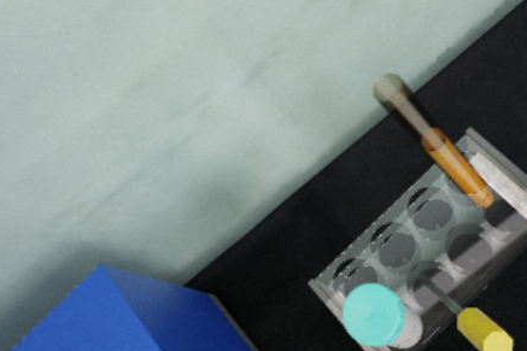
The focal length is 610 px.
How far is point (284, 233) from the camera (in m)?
0.509
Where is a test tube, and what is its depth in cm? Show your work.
Location: (425, 124)
Edges: (417, 144), (439, 125)
Apparent span = sqrt((439 - 417)^2 + (144 - 125)^2) = 29 px
Actual span: about 1.7 cm
Distance from the camera = focal length * actual span / apparent span = 610 * 1.7 / 29 = 35.8 cm
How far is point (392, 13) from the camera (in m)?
0.436
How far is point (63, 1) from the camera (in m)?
0.257
